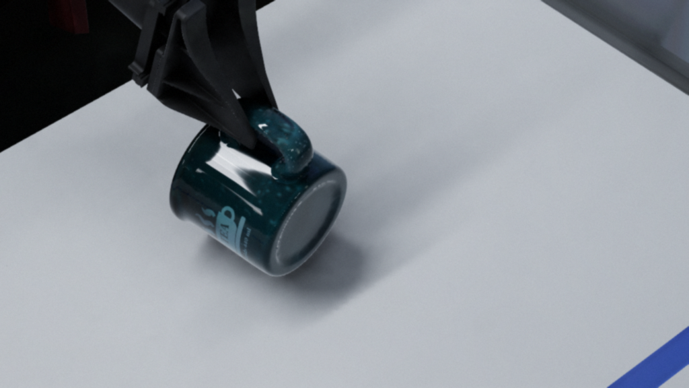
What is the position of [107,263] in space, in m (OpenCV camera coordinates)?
(-0.181, 0.053, 1.354)

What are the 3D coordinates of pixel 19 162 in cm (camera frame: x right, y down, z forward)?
(-26.4, -2.6, 143.8)

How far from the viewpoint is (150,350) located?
1.292 m

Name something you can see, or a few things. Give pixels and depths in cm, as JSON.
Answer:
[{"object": "dark green cup", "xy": [216, 185], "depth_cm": 128.0}]

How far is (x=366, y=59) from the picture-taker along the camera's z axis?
4.965ft

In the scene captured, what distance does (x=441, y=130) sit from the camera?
4.749ft

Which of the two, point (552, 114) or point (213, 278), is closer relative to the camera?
point (213, 278)

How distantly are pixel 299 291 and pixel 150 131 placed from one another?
0.220m

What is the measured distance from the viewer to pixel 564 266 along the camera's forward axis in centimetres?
133.7

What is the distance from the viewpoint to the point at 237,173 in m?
1.275

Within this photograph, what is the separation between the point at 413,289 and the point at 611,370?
0.162 metres

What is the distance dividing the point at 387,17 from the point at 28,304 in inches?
16.78

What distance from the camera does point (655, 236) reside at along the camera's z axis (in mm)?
1356

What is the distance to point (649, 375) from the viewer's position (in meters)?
1.260

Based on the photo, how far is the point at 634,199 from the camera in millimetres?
1385

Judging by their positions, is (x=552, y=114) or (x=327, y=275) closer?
(x=327, y=275)

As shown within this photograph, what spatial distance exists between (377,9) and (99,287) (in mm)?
387

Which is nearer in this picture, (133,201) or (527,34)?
(133,201)
